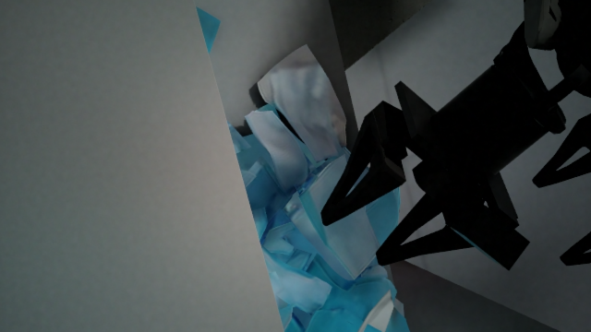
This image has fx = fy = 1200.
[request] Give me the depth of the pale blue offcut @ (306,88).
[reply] 940 mm
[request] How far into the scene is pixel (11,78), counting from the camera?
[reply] 450 mm
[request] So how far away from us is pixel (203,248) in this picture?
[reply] 509 mm
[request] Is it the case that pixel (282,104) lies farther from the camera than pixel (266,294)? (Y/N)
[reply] Y
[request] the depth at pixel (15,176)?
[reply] 459 mm
